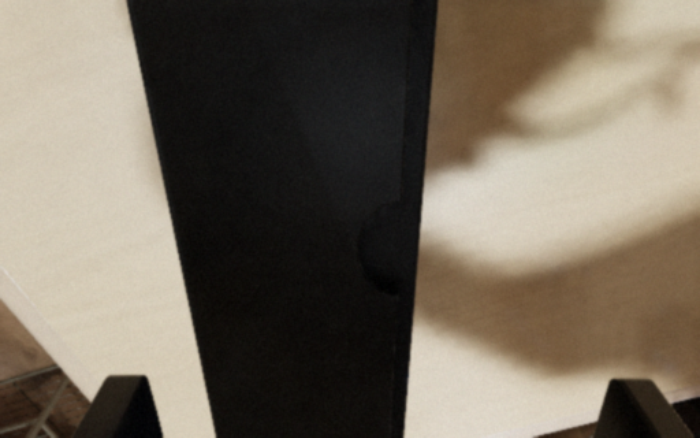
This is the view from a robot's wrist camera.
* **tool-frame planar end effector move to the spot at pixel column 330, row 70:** 0.3 in to the left, 2.4 in up
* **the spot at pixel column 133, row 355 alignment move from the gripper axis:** 5.6 in to the left, 5.5 in down
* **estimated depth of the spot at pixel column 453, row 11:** 8.4 in
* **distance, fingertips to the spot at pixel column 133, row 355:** 9.8 in
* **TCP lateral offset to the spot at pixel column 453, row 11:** 1.6 in to the right
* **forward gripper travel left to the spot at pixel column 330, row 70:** 0.3 in
